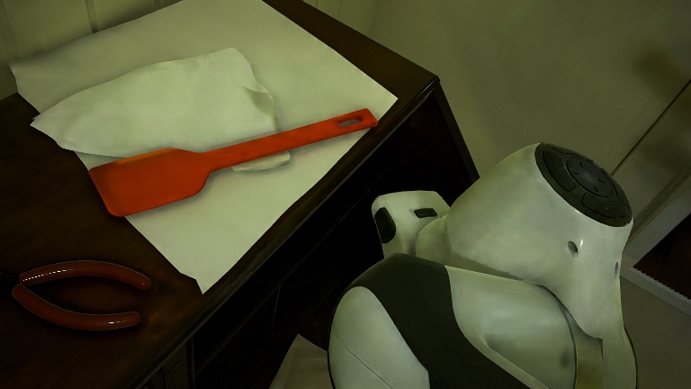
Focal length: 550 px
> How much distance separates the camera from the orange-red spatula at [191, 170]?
17.8 in
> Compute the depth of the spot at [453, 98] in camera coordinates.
46.1 in
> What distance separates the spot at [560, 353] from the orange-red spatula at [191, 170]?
12.1 in
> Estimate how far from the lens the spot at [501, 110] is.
43.9 in
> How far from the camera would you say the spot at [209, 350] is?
19.3 in
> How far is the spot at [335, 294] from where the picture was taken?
28.0 in
